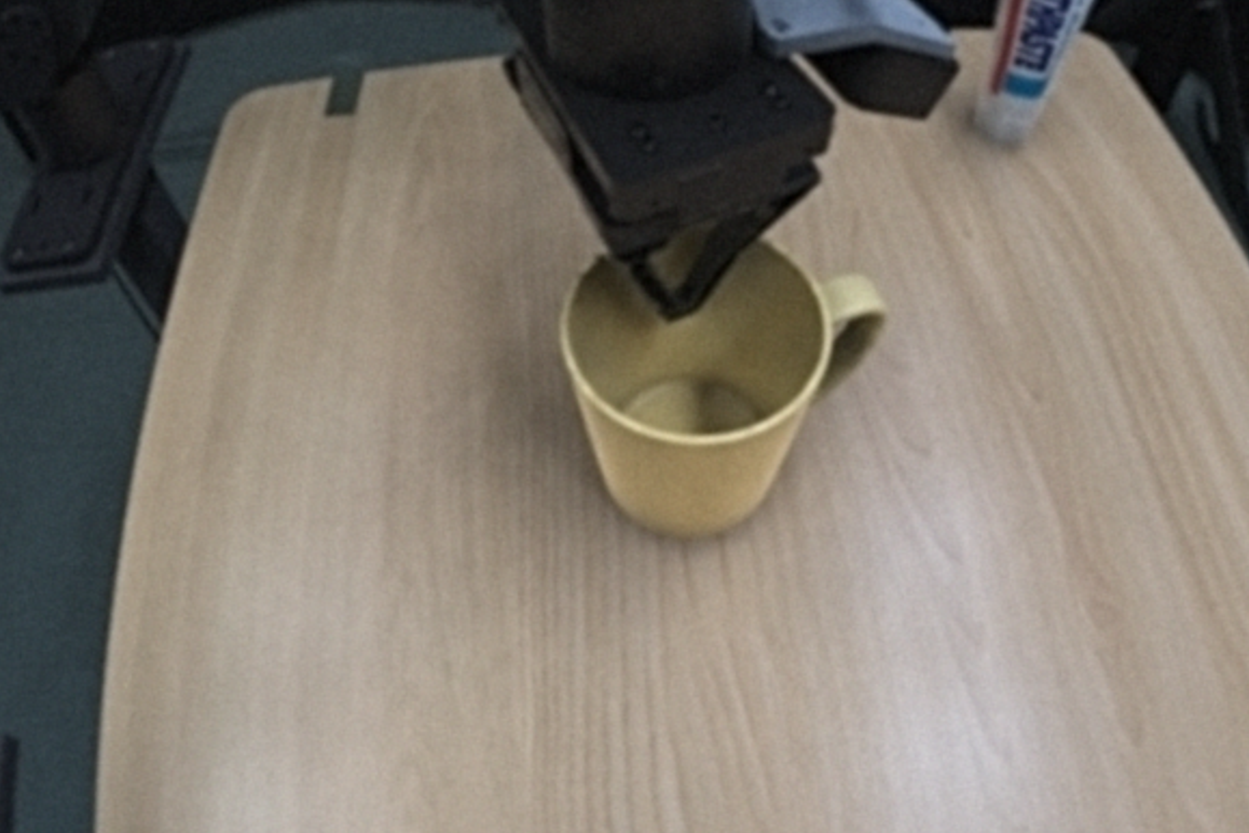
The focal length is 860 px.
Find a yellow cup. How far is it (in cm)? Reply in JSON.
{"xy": [738, 380], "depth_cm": 35.9}
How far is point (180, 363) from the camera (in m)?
0.39
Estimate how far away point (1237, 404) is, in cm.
36.1
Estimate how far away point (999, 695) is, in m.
0.29
